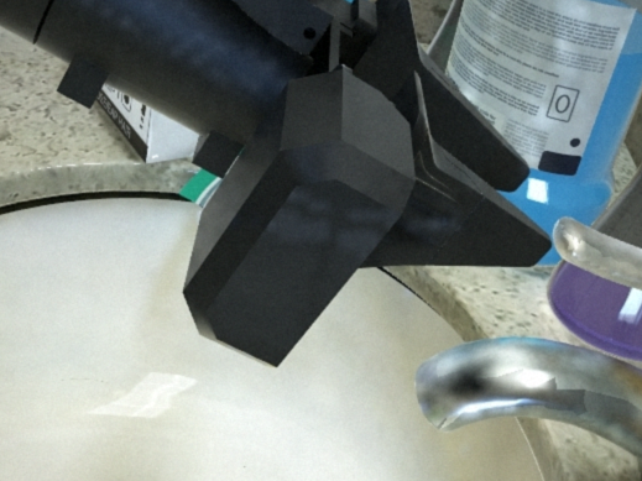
From where this photo was taken, how far away is the spot at <167, 1> in cm? Format: JSON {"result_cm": 23.8}
Pick the nearer of the spot at <411, 255> and the spot at <583, 73>. Format: JSON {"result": "spot at <411, 255>"}
what is distance of the spot at <61, 150> to the camera
I need it in cm. Format: JSON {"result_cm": 52.2}
